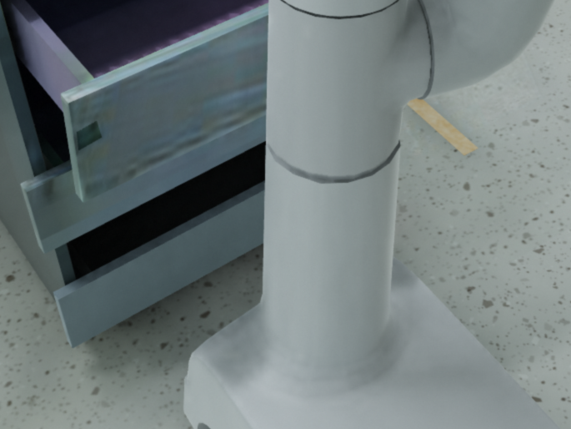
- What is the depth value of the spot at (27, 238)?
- Maybe 5.6 ft.
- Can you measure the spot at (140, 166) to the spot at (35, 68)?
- Roughly 0.7 ft.
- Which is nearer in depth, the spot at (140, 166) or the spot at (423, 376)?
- It looks like the spot at (140, 166) is nearer.
